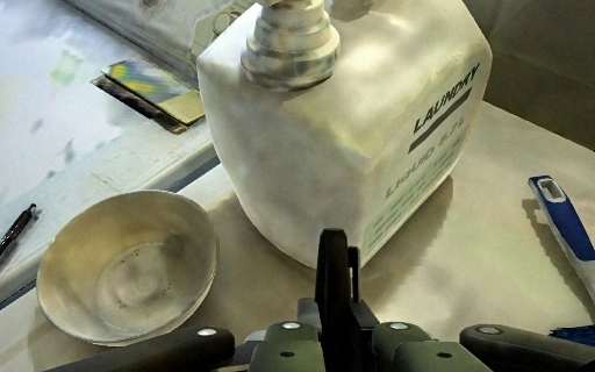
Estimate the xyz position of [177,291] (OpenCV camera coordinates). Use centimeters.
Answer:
(-10.4, 9.1, 36.9)

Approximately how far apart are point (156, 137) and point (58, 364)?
0.358 m

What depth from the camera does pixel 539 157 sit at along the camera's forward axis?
49.1cm

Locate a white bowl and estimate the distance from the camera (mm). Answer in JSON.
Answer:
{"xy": [151, 250], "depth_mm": 397}

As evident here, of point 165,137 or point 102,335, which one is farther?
point 165,137

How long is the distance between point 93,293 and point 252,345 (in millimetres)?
319

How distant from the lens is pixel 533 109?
2.621 ft

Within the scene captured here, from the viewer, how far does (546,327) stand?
0.357 metres

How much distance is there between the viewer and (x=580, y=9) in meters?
0.658

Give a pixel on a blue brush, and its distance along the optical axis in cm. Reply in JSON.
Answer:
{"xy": [580, 249], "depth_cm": 37.3}

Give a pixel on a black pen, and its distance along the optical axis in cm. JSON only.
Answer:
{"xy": [23, 220], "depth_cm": 51.6}

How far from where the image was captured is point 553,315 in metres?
0.364

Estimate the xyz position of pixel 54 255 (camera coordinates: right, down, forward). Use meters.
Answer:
(-0.199, 0.057, 0.348)

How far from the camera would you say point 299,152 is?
264 millimetres

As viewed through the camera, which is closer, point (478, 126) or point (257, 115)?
point (257, 115)

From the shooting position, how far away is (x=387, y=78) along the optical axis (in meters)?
0.258

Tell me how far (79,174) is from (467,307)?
50.3 cm

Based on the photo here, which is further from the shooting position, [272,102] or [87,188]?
[87,188]

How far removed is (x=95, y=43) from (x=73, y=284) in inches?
23.15

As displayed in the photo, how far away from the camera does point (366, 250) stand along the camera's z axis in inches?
13.84
